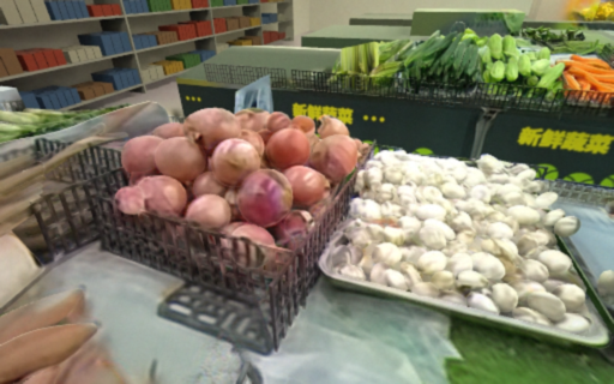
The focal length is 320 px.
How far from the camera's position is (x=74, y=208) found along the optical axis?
73.2cm

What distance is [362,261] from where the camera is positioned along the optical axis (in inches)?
22.27

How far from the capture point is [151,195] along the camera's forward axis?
0.51 meters

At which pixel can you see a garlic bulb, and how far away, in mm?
[504,301], 457 mm

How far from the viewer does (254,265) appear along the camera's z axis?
0.46 meters

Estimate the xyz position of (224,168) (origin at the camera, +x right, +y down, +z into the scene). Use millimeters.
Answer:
(-139, -40, 546)

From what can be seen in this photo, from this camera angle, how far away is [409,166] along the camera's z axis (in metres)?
0.77

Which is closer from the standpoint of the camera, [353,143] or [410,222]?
[410,222]

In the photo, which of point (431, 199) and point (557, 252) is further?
point (431, 199)

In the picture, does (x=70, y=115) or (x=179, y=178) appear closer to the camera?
(x=179, y=178)

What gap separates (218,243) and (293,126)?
1.089 ft

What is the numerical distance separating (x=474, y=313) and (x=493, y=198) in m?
0.36

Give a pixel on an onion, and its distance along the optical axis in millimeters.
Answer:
(240, 162), 547 millimeters

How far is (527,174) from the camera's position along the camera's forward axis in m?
0.78

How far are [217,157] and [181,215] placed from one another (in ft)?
0.39

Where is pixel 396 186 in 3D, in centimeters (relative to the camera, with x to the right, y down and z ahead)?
(20.4, -1.2, 73.6)

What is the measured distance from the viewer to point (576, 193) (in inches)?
33.45

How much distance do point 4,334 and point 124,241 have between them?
19.1 cm

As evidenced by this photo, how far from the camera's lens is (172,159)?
0.56 metres
